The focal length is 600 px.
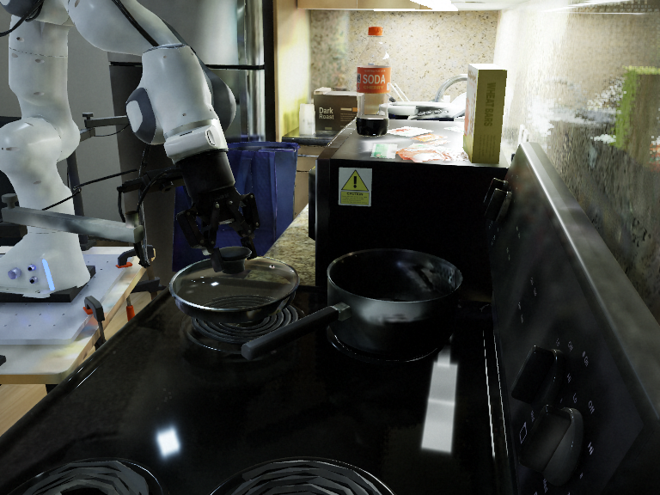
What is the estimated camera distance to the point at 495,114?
39.28 inches

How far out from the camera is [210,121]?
0.90 m

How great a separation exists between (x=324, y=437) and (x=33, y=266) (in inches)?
36.71

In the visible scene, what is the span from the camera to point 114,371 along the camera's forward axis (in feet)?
2.71

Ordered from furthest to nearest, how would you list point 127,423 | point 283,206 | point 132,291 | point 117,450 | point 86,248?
1. point 283,206
2. point 86,248
3. point 132,291
4. point 127,423
5. point 117,450

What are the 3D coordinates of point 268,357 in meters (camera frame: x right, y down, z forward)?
(-0.090, 0.160, 0.868)

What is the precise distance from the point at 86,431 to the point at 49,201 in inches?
29.69

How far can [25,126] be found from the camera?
121.8 cm

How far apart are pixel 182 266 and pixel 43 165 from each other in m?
0.63

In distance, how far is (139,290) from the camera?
160.2cm

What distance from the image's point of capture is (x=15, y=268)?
134.5 centimetres

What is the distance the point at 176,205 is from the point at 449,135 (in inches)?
34.73

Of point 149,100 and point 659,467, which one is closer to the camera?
point 659,467

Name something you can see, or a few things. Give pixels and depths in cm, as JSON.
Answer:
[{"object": "stove knob", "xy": [546, 373], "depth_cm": 42.7}, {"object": "black pot", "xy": [417, 310], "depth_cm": 81.8}, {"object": "glass pot lid", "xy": [275, 291], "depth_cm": 90.7}]

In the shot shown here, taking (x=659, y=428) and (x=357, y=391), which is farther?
(x=357, y=391)

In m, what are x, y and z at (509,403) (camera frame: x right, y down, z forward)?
(0.155, 0.135, 0.515)

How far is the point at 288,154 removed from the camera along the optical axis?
1871 mm

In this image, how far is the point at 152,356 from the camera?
2.839 feet
